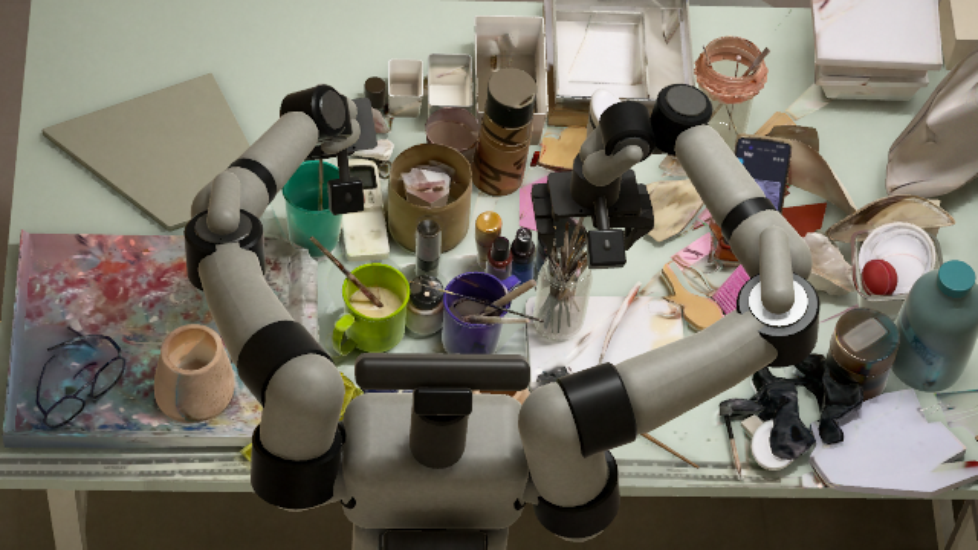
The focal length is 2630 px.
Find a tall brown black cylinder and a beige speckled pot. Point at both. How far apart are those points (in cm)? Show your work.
Tall brown black cylinder: pixel (500, 127), depth ~ 349.6 cm
Beige speckled pot: pixel (185, 353), depth ~ 339.0 cm
Offset in the image plane ~ 50.3 cm
Depth offset = 349.6 - 339.0 = 10.6 cm
Distance = sqrt(offset in the image plane**2 + depth offset**2) = sqrt(50.3**2 + 10.6**2) = 51.4 cm
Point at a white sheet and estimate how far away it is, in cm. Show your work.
Position in the image: (873, 443)
Edges: (869, 399), (906, 496)
Size in the image = sqrt((906 - 869)**2 + (496 - 399)**2) = 104 px
Real size ~ 14.2 cm
Depth = focal length * real size / size in the image = 2630 * 14.2 / 104 = 359.1 cm
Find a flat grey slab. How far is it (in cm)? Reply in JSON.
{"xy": [155, 173], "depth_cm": 358.7}
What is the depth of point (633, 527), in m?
4.243
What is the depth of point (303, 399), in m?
2.709
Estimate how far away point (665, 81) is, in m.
3.714
